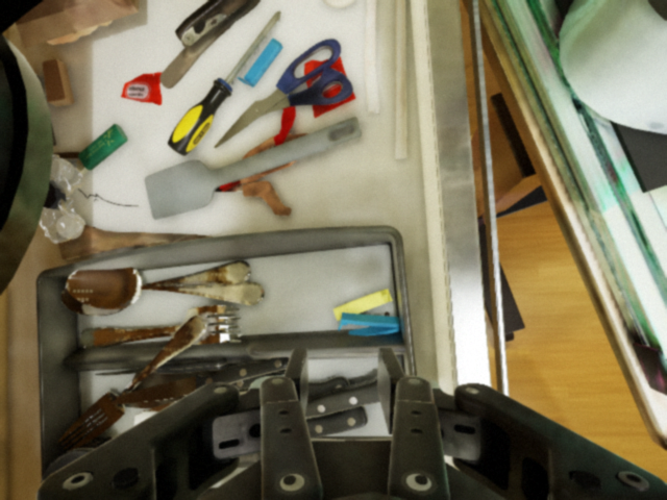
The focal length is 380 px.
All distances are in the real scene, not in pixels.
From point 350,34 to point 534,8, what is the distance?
0.179 metres

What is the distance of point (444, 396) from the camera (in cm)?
13.2

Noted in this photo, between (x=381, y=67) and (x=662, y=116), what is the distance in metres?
0.248

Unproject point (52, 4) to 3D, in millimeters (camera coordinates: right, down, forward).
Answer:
(-303, -265, 406)

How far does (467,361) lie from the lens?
0.727 feet

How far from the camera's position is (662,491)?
0.078 metres

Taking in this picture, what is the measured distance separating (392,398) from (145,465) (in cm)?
8.3

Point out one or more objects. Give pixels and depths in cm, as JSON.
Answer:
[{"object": "spoon", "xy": [94, 288], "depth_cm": 42.6}, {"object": "metal cutlery", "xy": [180, 340], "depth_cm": 40.5}, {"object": "grey spatula", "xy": [176, 196], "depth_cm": 42.9}, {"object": "scissors", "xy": [260, 105], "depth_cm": 42.2}]

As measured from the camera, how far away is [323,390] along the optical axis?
0.375 meters

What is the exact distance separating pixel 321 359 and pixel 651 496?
0.328 metres

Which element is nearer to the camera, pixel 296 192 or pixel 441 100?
pixel 441 100

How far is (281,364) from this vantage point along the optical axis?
1.235 ft

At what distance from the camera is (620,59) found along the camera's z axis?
25.3 cm

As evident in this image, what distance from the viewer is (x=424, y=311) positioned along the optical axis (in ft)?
1.243

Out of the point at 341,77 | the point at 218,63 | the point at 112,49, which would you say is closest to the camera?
the point at 341,77

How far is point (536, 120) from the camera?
13.36 inches

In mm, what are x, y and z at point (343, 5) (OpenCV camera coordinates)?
(11, -266, 410)

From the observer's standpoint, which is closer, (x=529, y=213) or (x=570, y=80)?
(x=570, y=80)
